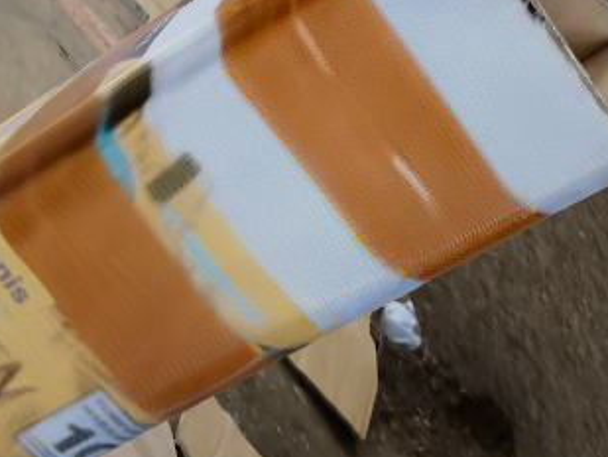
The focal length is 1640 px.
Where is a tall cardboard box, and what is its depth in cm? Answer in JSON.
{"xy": [144, 211], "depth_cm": 48.5}
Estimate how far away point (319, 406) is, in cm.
145.1
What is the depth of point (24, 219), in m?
0.50
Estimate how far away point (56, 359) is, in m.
0.51
